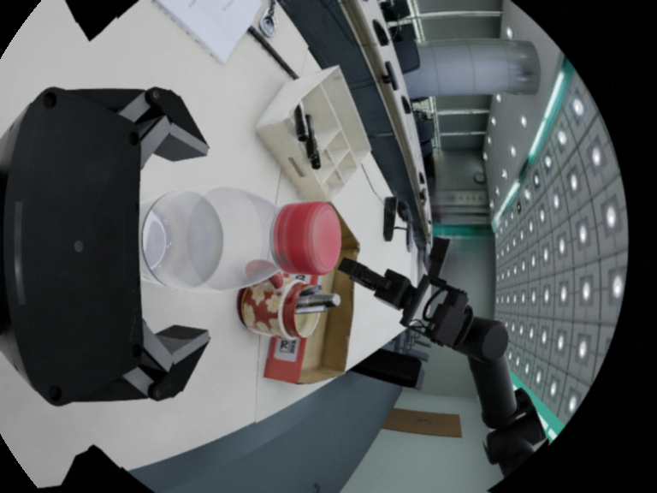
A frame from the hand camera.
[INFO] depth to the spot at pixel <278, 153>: 42.4 centimeters.
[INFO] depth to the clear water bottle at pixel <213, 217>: 10.9 centimeters.
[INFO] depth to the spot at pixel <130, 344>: 6.1 centimeters.
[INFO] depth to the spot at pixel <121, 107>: 6.9 centimeters.
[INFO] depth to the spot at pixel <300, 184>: 49.1 centimeters.
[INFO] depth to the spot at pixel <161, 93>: 8.5 centimeters.
